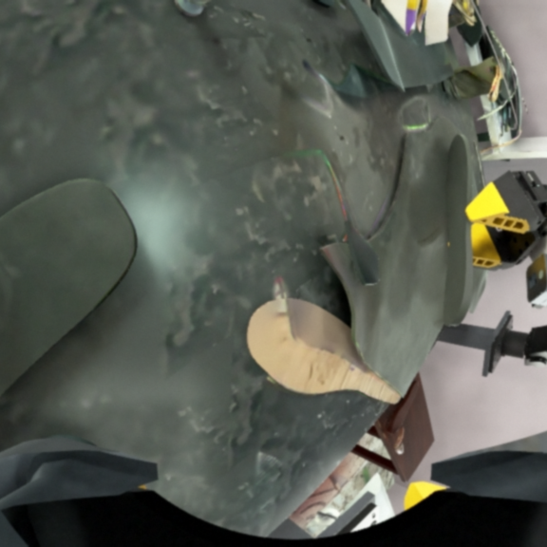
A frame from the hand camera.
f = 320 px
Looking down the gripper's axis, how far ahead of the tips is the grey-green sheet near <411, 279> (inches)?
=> 9.6 in.
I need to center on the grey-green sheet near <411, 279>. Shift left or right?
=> Right.
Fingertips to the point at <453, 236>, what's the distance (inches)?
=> 11.9 in.
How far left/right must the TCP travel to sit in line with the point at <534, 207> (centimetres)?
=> Right: 23.7 cm.
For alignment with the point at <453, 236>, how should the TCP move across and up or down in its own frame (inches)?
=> Right: 6.9 in, up: 1.7 in.
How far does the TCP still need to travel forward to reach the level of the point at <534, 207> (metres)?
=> 0.187 m.
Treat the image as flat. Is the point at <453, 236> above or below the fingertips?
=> Above.
